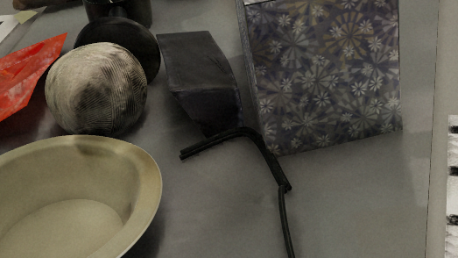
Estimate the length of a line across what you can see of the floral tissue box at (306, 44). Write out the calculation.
Actual span ≈ 11.5 cm
Endpoints: (243, 55), (399, 29)
Span in pixels = sqrt((399 - 243)^2 + (55 - 29)^2) = 158 px
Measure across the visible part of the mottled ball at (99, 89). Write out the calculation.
Actual span ≈ 8.2 cm
Endpoints: (44, 89), (146, 89)
Span in pixels = 146 - 44 = 102 px
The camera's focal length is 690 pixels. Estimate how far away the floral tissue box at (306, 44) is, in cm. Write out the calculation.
Distance = focal length * actual span / span in pixels = 690 * 11.5 / 158 = 50.2 cm
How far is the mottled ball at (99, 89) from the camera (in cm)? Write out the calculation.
Distance = focal length * actual span / span in pixels = 690 * 8.2 / 102 = 55.5 cm
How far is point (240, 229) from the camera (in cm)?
46.1
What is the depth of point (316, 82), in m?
0.499
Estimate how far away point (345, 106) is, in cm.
51.2
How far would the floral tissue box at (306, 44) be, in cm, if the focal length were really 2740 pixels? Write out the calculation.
Distance = focal length * actual span / span in pixels = 2740 * 11.5 / 158 = 199.4 cm
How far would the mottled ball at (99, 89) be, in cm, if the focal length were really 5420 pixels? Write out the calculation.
Distance = focal length * actual span / span in pixels = 5420 * 8.2 / 102 = 435.7 cm
